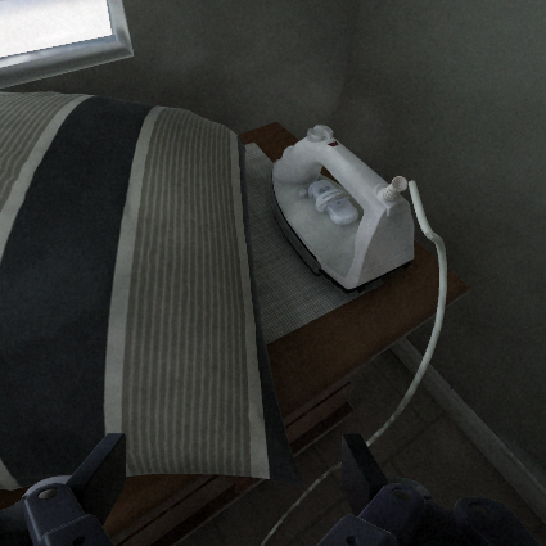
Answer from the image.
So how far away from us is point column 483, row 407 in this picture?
935 mm.
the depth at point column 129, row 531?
523 mm.
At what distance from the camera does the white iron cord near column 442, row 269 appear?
343 mm.
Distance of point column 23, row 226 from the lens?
246 mm.
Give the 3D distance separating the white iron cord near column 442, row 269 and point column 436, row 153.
478 mm.
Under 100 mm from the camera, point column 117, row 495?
No.
